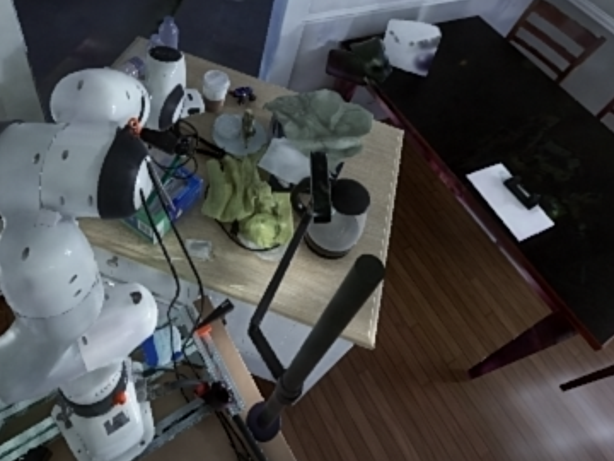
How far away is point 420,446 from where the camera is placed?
2051 millimetres

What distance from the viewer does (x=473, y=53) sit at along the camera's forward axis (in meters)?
2.22

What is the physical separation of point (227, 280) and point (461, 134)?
1220mm

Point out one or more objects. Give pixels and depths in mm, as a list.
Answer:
- green towel [270,221]: 1253 mm
- grey green cloth [331,134]: 1219 mm

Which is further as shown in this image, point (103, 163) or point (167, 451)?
point (167, 451)

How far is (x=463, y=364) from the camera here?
2.26 m

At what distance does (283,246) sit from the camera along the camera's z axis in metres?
1.28

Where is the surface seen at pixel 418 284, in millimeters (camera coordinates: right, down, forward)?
(557, 226, 2401)

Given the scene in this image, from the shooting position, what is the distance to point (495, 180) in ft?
5.91

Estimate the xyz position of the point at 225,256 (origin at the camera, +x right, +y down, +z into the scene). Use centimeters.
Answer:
(-21.3, 5.1, 122.9)

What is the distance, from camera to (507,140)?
6.357 feet

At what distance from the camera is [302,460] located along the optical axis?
1.92 meters

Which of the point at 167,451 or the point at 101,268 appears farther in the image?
the point at 101,268

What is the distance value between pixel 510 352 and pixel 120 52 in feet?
8.62

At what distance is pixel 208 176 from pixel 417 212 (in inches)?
61.91

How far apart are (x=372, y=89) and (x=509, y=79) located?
0.72m

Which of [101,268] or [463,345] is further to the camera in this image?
[463,345]

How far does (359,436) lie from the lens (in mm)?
2009
